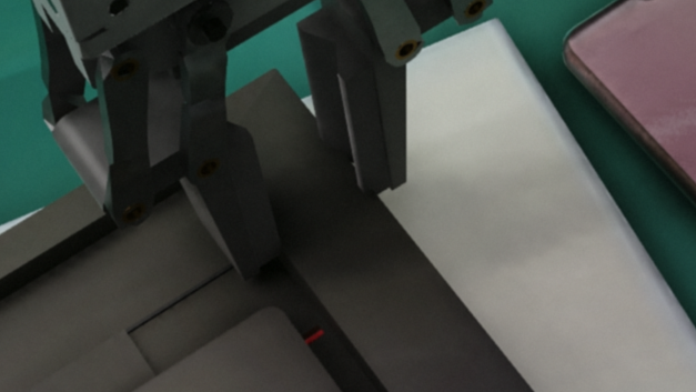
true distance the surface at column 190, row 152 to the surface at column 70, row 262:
0.091 meters
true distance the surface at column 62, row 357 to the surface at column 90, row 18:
0.145 meters
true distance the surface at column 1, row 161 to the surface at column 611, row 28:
0.180 meters
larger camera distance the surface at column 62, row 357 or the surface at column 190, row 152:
the surface at column 62, row 357
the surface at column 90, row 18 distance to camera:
0.339 meters
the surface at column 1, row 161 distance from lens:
0.533 meters
